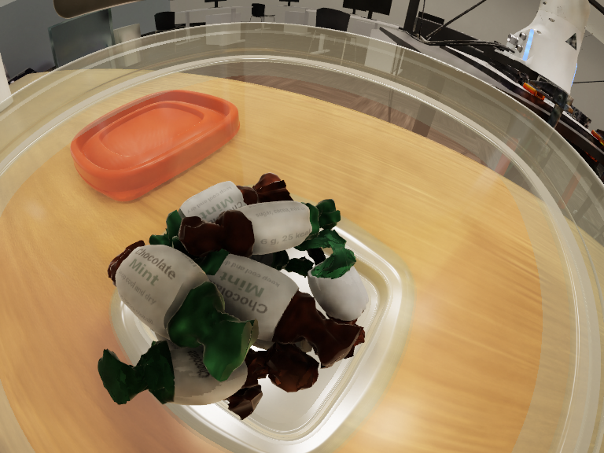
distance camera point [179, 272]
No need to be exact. 0.05 metres
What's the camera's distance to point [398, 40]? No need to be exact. 0.48 metres
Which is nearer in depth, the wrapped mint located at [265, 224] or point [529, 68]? The wrapped mint located at [265, 224]
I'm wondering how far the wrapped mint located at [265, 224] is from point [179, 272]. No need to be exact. 0.03 metres
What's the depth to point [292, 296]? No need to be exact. 0.06 metres
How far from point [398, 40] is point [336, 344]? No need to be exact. 0.66 metres
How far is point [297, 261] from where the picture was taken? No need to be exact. 0.08 metres
